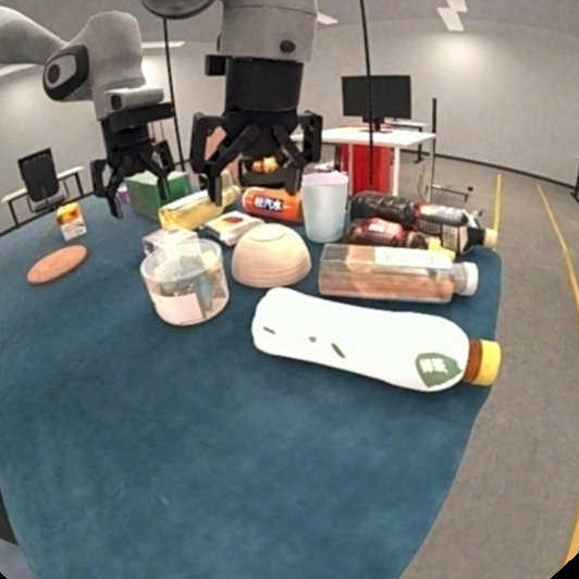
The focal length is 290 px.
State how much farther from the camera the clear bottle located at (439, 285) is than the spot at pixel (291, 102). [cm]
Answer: About 7.6 centimeters
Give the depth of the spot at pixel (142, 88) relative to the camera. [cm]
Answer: About 28.2 centimeters
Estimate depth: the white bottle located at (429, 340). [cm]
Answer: About 20.6 centimeters
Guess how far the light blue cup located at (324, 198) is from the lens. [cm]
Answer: About 42.7 centimeters
